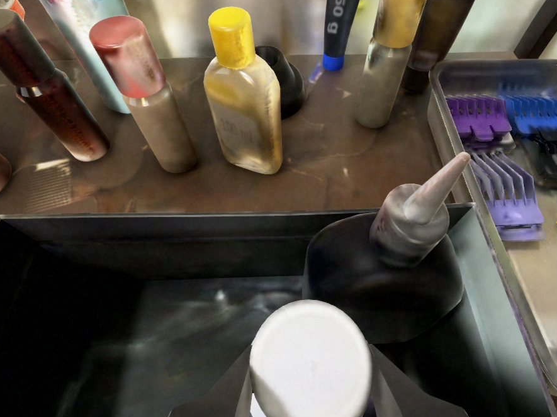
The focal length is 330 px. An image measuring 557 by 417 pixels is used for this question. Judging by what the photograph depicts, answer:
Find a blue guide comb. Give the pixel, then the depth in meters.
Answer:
(552, 106), 0.272 meters

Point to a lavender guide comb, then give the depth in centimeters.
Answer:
(516, 212), 21.9 centimeters

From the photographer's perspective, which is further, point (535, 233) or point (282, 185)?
point (282, 185)

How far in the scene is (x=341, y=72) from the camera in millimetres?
341

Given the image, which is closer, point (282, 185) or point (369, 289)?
point (369, 289)

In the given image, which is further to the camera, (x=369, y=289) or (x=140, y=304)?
(x=140, y=304)

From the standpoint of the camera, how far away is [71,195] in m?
0.276

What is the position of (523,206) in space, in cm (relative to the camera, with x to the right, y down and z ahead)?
(17.1, -0.1, 22.1)

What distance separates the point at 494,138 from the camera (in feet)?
0.883

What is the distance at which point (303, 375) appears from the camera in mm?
83

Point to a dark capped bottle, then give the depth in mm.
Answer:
(56, 112), 245 mm

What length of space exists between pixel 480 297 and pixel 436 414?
106mm

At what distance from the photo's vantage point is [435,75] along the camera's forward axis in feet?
0.865

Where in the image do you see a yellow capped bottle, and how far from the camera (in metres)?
[254, 144], 0.245 metres

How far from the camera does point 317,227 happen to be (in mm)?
166

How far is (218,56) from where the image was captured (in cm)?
19.0

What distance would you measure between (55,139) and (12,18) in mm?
126

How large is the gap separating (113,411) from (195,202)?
0.468ft

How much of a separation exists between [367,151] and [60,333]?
0.254 meters

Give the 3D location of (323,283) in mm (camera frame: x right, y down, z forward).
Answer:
(19, 31, 134)

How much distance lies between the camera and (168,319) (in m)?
0.219
